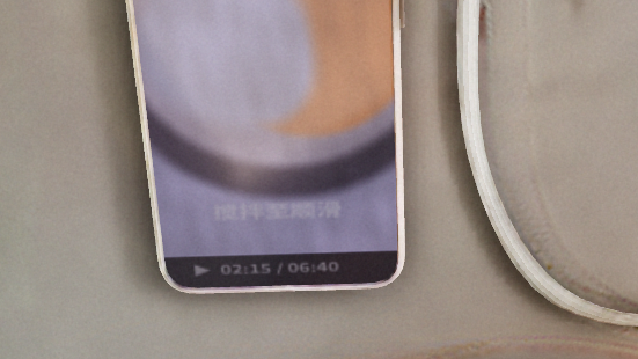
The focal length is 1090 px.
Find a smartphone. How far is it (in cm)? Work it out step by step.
Pixel: (237, 78)
Opposite edges: (140, 118), (401, 117)
Apparent size = sqrt((401 - 140)^2 + (118 - 117)^2) = 261 px
Physical size: about 7.7 cm
Distance from the camera = focal length * physical size / apparent size = 1090 * 7.7 / 261 = 32.2 cm
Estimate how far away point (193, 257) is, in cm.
33.7
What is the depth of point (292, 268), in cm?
33.9
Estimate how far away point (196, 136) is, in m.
0.32
